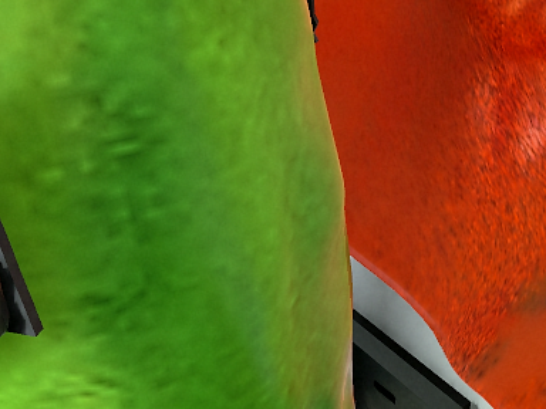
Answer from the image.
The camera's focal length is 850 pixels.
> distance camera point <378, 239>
About 0.258 m.
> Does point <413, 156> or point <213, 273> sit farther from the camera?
Point <413, 156> sits farther back.
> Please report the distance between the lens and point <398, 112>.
Somewhere near 0.279 m.
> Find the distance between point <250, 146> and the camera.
Point <250, 146> sits about 0.061 m away.
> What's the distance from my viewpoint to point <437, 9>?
It's 0.287 m away.
